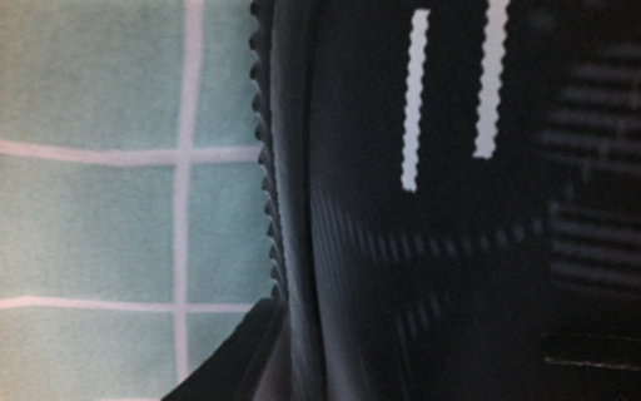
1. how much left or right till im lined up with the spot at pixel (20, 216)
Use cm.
Left: 10.6 centimeters.
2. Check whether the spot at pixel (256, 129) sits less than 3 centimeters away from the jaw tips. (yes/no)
No.
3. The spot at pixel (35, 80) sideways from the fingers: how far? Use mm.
Left: 96 millimeters.
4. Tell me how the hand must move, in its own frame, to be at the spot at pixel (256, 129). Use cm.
Left: 5.9 centimeters; up: 3.4 centimeters; forward: 2.4 centimeters.
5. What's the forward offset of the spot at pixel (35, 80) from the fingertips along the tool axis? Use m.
0.009 meters.
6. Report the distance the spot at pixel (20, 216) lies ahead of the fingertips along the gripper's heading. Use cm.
1.3 centimeters.
